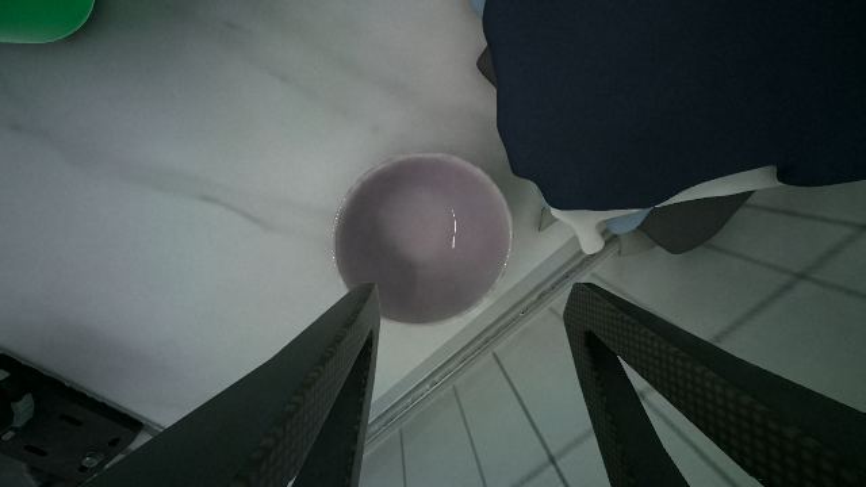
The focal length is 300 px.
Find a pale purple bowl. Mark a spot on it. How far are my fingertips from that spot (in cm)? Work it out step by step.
Where the fingertips would meet: at (474, 301), depth ≈ 8.3 cm
Pale purple bowl: at (451, 261), depth ≈ 24.3 cm
Forward = object depth - fingertip depth = 24.3 - 8.3 = 16.0 cm
Right of the fingertips ≈ 0.4 cm
Down from the fingertips ≈ -0.1 cm
Distance = √(forward² + right² + down²) = √(16.0² + 0.4² + (-0.1)²) = 16.0 cm
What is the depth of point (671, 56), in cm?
14.6
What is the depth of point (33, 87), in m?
0.172
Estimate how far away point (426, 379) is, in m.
0.309
